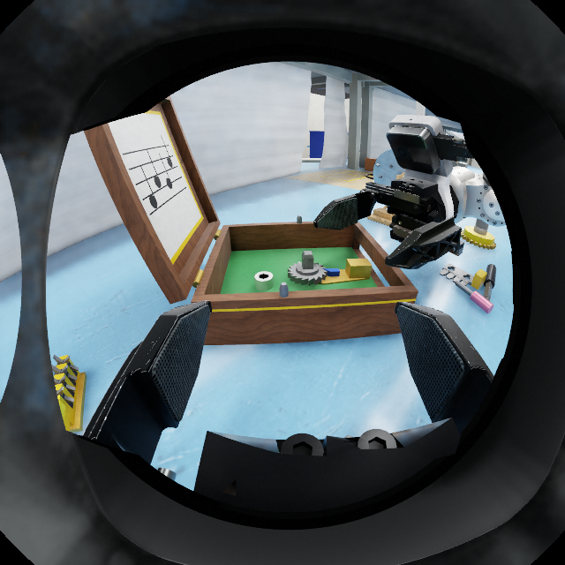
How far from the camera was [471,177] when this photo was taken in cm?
21.3

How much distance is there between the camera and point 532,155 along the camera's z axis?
0.41 inches

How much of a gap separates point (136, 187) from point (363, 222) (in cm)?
37.3

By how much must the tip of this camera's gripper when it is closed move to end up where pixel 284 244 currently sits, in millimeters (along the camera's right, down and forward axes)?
(-7, -54, 193)

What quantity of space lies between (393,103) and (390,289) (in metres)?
1.398

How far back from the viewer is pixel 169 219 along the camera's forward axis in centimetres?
18.9

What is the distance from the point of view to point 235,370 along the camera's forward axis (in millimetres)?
172

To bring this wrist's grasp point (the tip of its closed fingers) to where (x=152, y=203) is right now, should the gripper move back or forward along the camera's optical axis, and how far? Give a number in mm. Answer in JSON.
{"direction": "forward", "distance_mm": 57}

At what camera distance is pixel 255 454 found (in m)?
0.026

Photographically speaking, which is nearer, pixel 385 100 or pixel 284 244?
pixel 284 244

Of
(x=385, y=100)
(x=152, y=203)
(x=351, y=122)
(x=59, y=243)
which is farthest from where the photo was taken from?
(x=385, y=100)

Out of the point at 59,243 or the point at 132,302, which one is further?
the point at 59,243

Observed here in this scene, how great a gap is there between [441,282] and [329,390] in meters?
0.199

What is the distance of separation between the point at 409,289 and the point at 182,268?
0.568 feet

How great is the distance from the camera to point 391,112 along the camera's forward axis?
3.531 ft

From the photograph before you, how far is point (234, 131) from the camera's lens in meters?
0.609

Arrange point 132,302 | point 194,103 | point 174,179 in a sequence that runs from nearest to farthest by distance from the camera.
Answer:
point 174,179 < point 132,302 < point 194,103

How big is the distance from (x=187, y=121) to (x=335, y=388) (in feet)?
2.051

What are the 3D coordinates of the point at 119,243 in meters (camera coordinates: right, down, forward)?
(-0.281, -0.068, 0.383)

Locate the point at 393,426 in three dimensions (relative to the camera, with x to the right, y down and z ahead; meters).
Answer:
(0.067, 0.087, 0.129)

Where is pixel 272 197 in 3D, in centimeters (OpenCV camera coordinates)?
(-2.4, -19.8, 58.0)

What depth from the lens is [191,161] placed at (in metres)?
0.244

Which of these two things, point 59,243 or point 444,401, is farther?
point 59,243

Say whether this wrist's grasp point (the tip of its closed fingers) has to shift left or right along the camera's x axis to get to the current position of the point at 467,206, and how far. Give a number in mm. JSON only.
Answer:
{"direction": "right", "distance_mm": 193}

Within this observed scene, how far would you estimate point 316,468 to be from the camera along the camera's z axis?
24 millimetres

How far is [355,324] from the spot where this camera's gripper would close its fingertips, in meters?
0.090

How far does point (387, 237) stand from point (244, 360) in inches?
11.74
